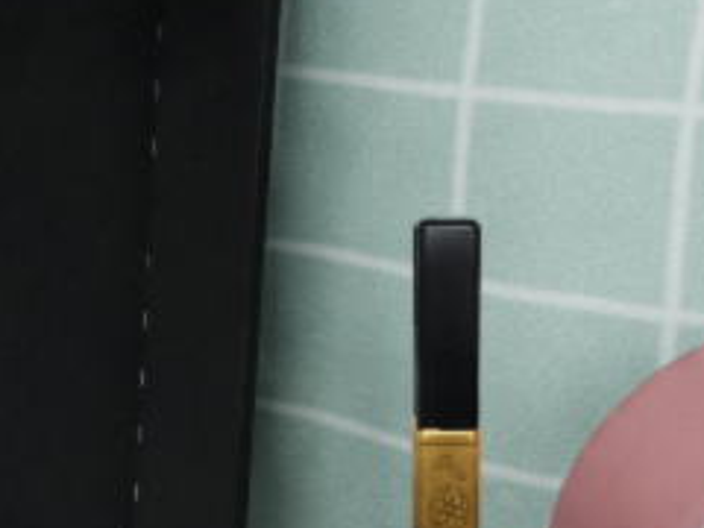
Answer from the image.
(1) From the camera, how far is pixel <16, 189>? [millimeters] Answer in JSON.
Solution: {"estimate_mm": 272}
(2) How far from the camera would you say pixel <239, 312> is? [millimeters] Answer in JSON.
Solution: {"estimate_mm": 213}
(3) Estimate the camera's range to pixel <550, 195>. [millimeters] Answer in JSON.
Solution: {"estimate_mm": 211}
(4) Estimate how far from the lens pixel <198, 350> is. [millimeters] Answer in JSON.
Solution: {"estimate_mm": 219}
(5) I want to know how far pixel <506, 156> is from the camera. [millimeters] Answer in JSON.
Solution: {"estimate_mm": 215}
(6) Say the depth of pixel <520, 171>. [millimeters] Answer in JSON.
Solution: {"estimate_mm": 214}
